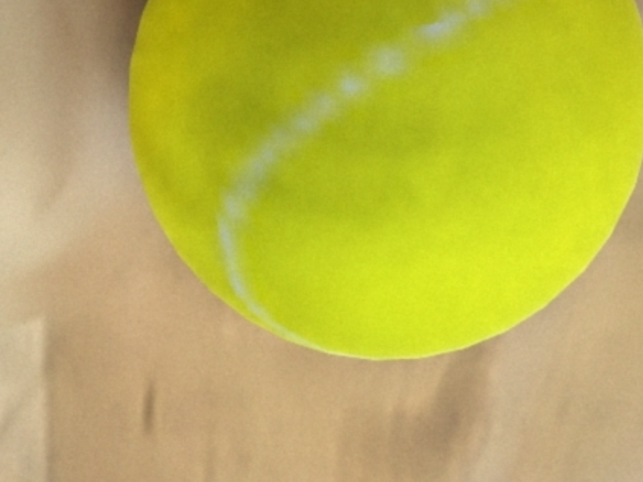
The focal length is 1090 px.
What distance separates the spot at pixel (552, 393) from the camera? 19.3 centimeters or so.
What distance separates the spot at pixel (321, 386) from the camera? 19.0 centimeters or so.
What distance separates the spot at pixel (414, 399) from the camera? 19.2 centimeters or so.
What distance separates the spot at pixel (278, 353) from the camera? 18.7 centimeters or so.
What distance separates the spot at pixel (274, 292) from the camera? 12.0 centimeters or so.
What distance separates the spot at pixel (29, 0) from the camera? 16.0 centimeters or so.
